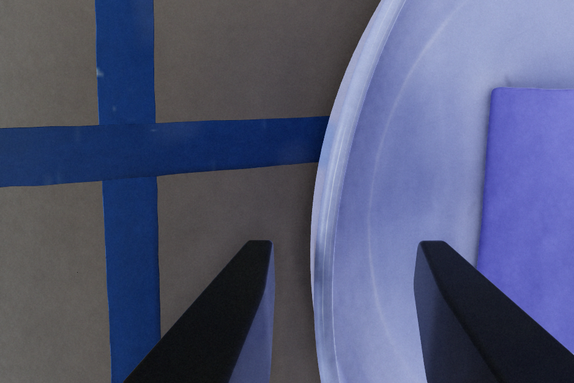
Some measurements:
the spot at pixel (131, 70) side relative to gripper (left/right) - left
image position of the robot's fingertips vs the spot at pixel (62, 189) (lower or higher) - lower
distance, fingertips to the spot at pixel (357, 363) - 5.1 centimetres
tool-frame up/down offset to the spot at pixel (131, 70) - up 2.4 centimetres
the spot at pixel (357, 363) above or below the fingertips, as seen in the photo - below
